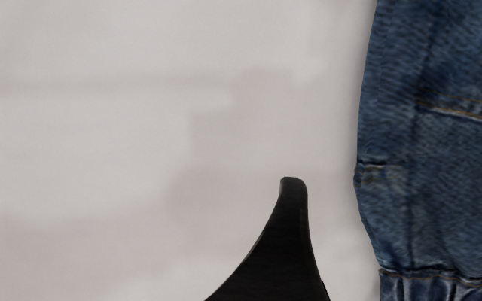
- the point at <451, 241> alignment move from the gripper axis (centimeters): 4.2 right, then 4.8 down
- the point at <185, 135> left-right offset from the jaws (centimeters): 7.4 left
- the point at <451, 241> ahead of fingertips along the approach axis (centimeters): 4.4
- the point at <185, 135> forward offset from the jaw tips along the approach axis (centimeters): 6.4
